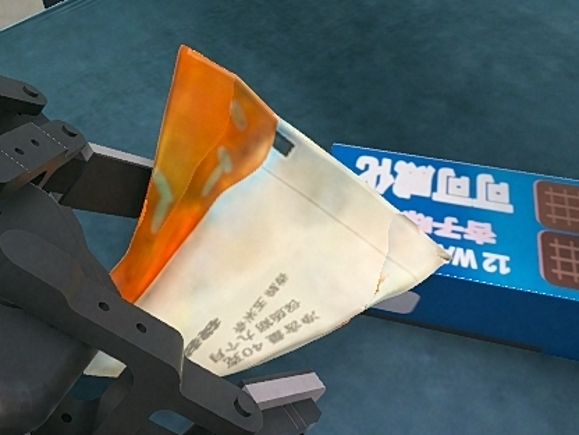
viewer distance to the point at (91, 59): 33 centimeters
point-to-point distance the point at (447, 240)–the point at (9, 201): 14 centimeters
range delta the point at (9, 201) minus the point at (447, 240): -8 centimeters
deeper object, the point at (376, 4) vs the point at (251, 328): The point at (376, 4)
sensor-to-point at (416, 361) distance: 24 centimeters
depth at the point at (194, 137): 19 centimeters
